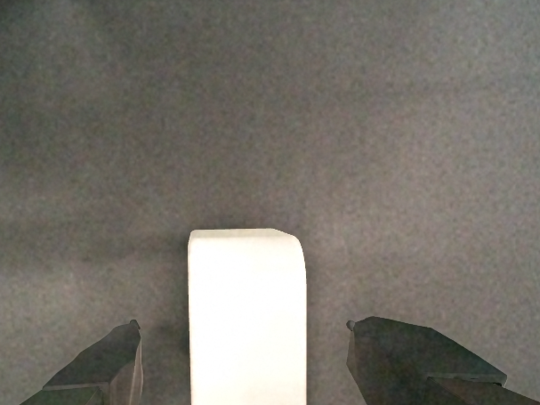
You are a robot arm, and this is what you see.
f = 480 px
the spot at (307,394) along-axis distance ahead of gripper: 14 mm
lateral correction for the spot at (523,196): right
the spot at (146,220) along-axis offset from the gripper tips: 31 mm
gripper-frame vertical shift to the spot at (523,196): up 21 mm
forward distance from the fingertips along the tool axis to the spot at (523,196): 35 mm
